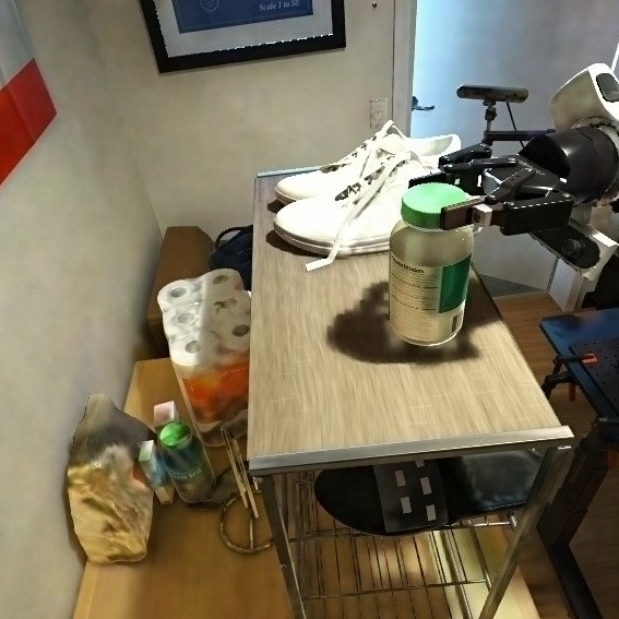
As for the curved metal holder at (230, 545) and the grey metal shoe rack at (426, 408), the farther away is the curved metal holder.
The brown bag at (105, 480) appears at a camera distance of 0.979 m.
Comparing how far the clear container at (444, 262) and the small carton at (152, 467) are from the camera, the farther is the small carton.
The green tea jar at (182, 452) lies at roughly 1.017 m from the camera.
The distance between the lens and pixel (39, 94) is 1.084 m.
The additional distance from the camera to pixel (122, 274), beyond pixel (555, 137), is 1.059 m.
